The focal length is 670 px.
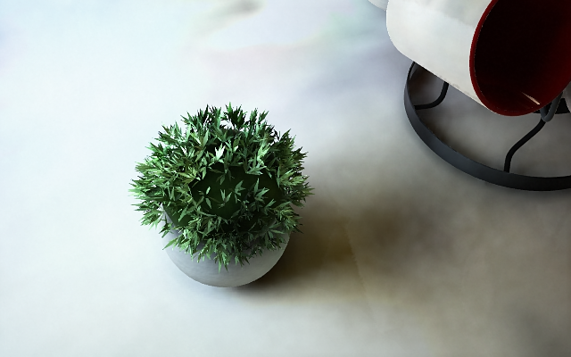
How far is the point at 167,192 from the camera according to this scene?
0.406 metres

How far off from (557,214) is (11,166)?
423mm

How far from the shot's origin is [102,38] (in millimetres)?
631

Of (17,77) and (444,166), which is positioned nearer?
(444,166)

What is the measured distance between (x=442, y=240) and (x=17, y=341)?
29.8 centimetres

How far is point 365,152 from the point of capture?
21.69 inches

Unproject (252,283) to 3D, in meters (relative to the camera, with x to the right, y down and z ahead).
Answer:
(-0.022, 0.072, 0.463)

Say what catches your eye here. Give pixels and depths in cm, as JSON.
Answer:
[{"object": "small potted plant", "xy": [227, 226], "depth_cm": 39.5}, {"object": "mug rack", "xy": [508, 182], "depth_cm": 52.7}]

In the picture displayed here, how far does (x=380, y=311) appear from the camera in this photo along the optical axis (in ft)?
1.487

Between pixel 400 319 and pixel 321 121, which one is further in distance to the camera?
pixel 321 121

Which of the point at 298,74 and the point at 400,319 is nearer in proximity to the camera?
the point at 400,319

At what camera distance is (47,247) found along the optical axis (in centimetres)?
47.4

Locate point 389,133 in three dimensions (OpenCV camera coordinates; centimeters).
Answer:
(8.7, -3.8, 56.7)

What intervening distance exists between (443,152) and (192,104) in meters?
0.215

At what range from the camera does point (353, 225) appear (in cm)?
50.0

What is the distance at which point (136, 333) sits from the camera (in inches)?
17.06

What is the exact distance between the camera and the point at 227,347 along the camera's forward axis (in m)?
0.430

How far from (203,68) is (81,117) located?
0.118m
